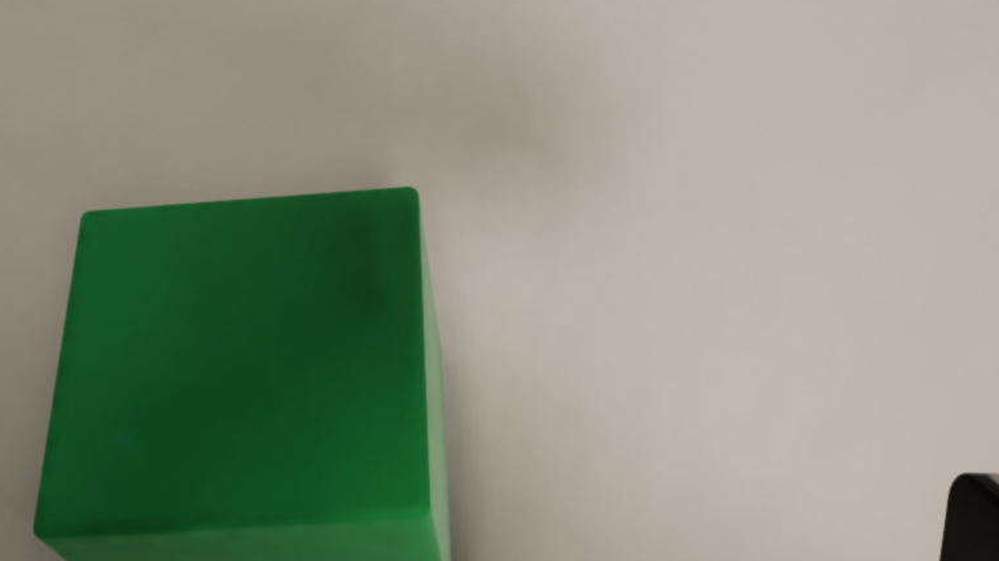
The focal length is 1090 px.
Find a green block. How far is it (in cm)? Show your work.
Pixel: (210, 504)
Endpoints: (49, 421), (443, 401)
Size in the image = sqrt((443 - 49)^2 + (421 - 401)^2) = 395 px
Real size ≈ 5.2 cm
Distance = focal length * real size / size in the image = 1090 * 5.2 / 395 = 14.3 cm
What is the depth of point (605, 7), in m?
0.237
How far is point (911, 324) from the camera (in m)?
0.192
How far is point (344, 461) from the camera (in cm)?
13.4
